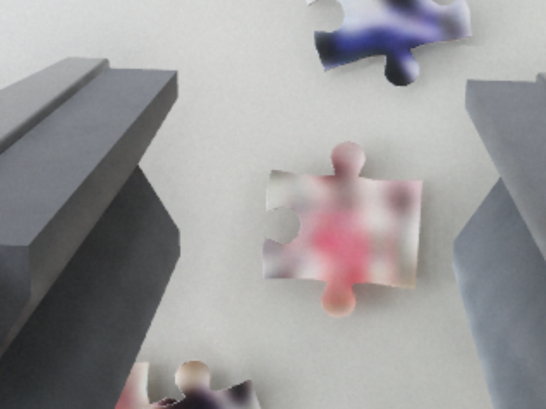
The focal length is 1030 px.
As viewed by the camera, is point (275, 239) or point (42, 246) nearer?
point (42, 246)

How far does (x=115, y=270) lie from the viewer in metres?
0.093

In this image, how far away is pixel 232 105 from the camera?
0.140 m

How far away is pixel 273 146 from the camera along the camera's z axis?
0.457 ft

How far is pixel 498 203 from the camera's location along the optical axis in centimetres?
10.7

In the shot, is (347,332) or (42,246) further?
(347,332)

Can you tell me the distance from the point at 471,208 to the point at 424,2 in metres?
0.028

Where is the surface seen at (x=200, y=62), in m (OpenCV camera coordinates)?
(-0.010, -0.019, 0.141)

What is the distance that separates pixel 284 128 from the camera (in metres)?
0.139

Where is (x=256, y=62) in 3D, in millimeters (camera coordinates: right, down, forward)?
(-2, -19, 140)

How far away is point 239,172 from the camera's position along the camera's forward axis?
0.457 feet

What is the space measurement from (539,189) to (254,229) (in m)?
0.072

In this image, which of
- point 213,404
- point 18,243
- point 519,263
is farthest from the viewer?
point 213,404

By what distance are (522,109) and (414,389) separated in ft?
0.175

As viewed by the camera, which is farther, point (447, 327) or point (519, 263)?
point (447, 327)

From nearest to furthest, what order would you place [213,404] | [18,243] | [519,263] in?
[18,243]
[519,263]
[213,404]

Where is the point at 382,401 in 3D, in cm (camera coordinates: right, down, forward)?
(1.5, 2.6, 13.7)

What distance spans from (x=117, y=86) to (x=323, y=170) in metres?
0.044

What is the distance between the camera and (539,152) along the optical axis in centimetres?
8.0

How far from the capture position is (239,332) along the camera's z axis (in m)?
0.138

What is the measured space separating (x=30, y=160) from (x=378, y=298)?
0.072 metres

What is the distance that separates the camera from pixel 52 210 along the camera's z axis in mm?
64

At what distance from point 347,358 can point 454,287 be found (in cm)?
1.7
